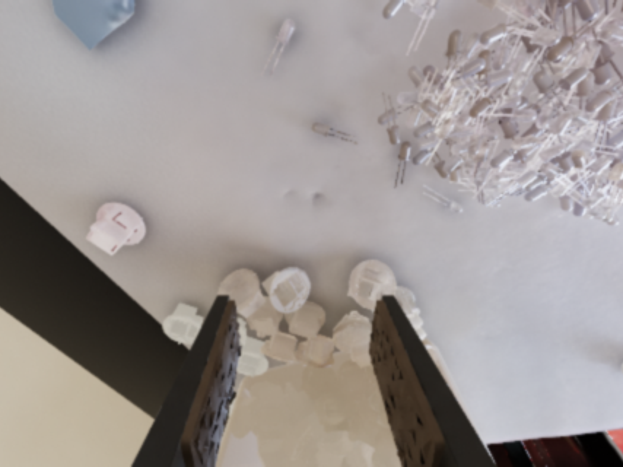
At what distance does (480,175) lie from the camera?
0.144 meters

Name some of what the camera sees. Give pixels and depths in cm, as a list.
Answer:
- translucent cap [282,291]: 19.4 cm
- white plastic cap [117,231]: 16.4 cm

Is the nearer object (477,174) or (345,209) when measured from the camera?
(477,174)

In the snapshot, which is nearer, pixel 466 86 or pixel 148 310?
pixel 466 86

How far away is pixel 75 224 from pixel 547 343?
337mm

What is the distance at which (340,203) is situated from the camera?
6.51 inches

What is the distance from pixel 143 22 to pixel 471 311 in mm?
250

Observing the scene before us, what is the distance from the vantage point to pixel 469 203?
163 mm

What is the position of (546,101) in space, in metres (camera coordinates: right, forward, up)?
(0.100, 0.129, 0.057)

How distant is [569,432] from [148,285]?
389 mm

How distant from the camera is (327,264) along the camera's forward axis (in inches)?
7.43

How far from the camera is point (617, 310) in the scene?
0.197m

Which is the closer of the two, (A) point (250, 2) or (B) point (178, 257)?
(A) point (250, 2)

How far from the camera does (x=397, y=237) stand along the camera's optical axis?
17.6cm

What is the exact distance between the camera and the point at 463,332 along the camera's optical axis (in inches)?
8.51

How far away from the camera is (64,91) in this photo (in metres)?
0.138

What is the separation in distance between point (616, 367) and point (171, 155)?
341 millimetres

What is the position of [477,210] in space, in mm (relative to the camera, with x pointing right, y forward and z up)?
(92, 165, 13)
